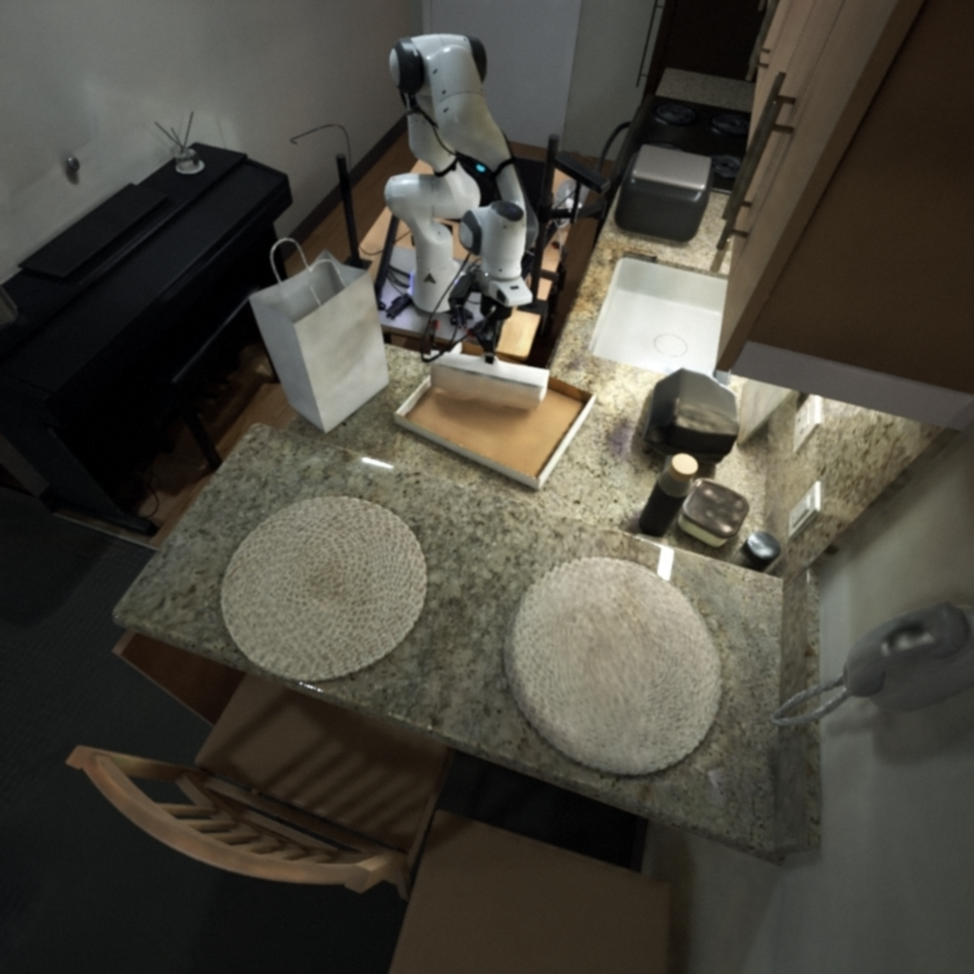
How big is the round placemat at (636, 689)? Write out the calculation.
Physical size ≈ 38.8 cm
Edge pixels: (531, 584), (695, 748)
Size in pixels = sqrt((695 - 531)^2 + (748 - 584)^2) = 232 px
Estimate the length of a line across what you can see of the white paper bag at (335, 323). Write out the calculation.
Physical size ≈ 27.0 cm
Edge pixels: (267, 349), (377, 308)
Size in pixels = sqrt((377 - 267)^2 + (349 - 308)^2) = 117 px
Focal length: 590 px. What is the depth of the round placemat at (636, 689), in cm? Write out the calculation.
Depth = focal length * physical size / size in pixels = 590 * 38.8 / 232 = 98.7 cm
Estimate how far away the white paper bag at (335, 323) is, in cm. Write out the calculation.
Depth = focal length * physical size / size in pixels = 590 * 27.0 / 117 = 136.2 cm
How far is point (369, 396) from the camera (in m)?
1.545
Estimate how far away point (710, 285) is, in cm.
199.9
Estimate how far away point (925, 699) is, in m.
0.662
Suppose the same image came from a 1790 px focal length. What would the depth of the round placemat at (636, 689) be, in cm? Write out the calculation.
Depth = focal length * physical size / size in pixels = 1790 * 38.8 / 232 = 299.4 cm
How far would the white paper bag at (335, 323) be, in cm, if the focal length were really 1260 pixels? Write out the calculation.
Depth = focal length * physical size / size in pixels = 1260 * 27.0 / 117 = 290.8 cm
